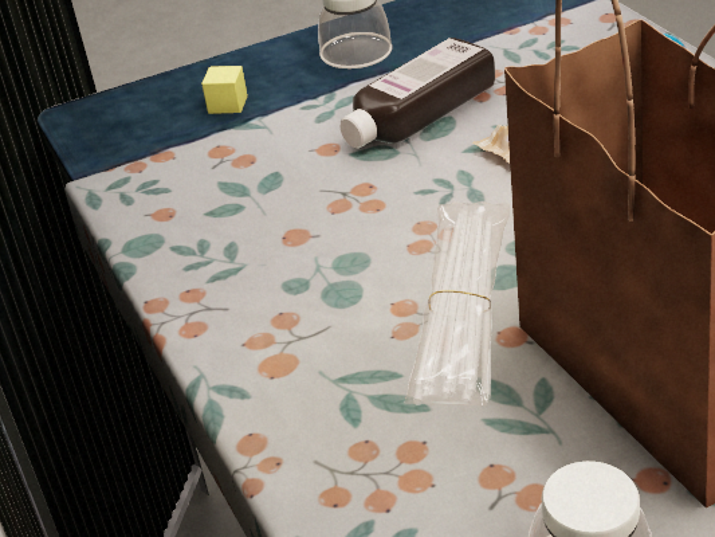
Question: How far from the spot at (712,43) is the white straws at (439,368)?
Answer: The distance of the white straws at (439,368) from the spot at (712,43) is about 2034 millimetres.

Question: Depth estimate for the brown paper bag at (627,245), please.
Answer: The brown paper bag at (627,245) sits 721 millimetres from the camera.

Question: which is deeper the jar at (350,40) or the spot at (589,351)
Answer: Depth comparison of the jar at (350,40) and the spot at (589,351): the farther is the jar at (350,40).

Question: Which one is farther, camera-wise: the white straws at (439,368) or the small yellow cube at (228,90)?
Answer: Of the white straws at (439,368) and the small yellow cube at (228,90), the one sitting further away is the small yellow cube.

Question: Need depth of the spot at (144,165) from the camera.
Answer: The estimated depth of the spot at (144,165) from the camera is 1163 millimetres.

